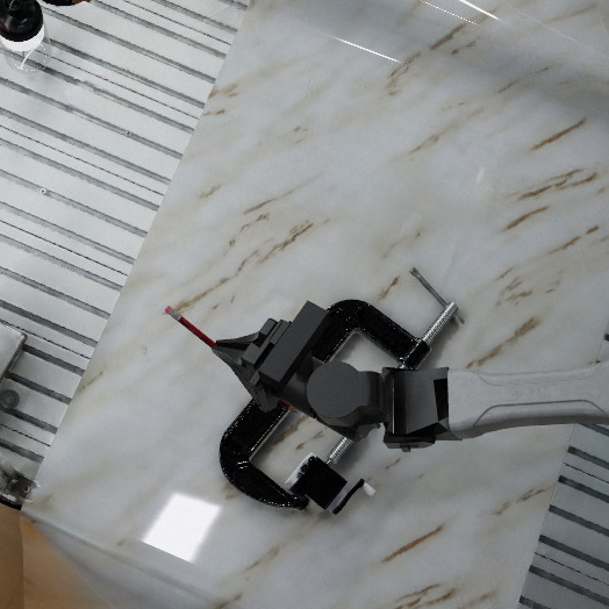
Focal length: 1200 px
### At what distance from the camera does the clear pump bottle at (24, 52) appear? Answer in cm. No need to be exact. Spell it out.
one hundred fifty-five centimetres

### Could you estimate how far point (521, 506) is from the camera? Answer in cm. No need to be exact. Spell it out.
one hundred fifty-one centimetres

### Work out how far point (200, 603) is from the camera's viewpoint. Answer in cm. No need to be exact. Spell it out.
one hundred forty-six centimetres

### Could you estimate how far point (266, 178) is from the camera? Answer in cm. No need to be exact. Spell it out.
one hundred sixty centimetres

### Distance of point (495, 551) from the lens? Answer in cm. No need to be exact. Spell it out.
one hundred forty-nine centimetres

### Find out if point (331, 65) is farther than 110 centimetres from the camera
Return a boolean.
true

